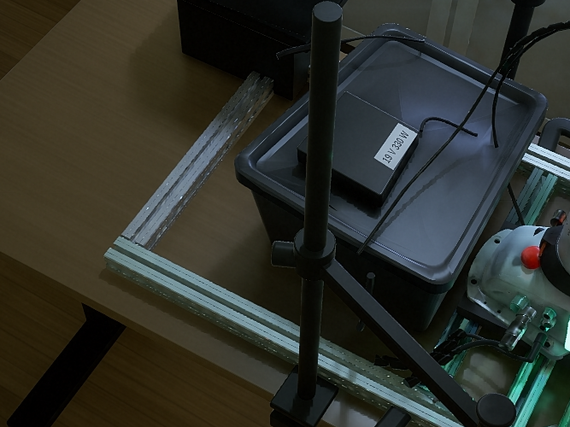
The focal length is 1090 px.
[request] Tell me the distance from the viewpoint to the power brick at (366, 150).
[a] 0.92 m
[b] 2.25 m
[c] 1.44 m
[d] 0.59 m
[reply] c
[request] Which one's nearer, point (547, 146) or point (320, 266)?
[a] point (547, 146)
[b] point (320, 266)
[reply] b
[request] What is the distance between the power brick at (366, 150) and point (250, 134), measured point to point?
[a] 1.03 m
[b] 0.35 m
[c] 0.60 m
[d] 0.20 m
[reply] b
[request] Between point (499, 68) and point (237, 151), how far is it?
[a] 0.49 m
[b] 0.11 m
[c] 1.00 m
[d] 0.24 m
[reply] a
